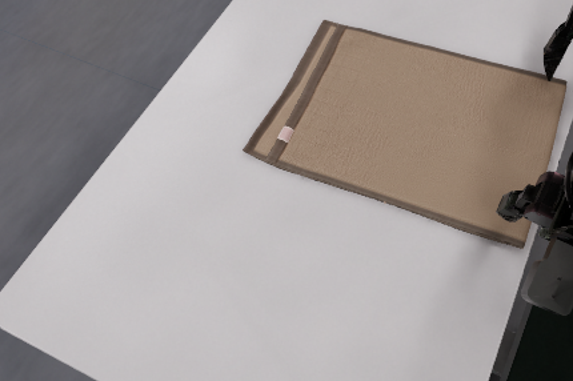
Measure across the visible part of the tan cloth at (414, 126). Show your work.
Real size: about 40.1 cm
Edge pixels: (285, 89), (547, 165)
Apparent size = sqrt((547 - 285)^2 + (165 - 89)^2) = 273 px
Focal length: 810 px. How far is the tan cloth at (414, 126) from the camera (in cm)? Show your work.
Depth = focal length * real size / apparent size = 810 * 40.1 / 273 = 119.0 cm
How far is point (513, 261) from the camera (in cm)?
106.2
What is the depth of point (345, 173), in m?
1.167
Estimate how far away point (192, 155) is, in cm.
121.1
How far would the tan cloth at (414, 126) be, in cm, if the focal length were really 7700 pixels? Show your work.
Depth = focal length * real size / apparent size = 7700 * 40.1 / 273 = 1131.0 cm
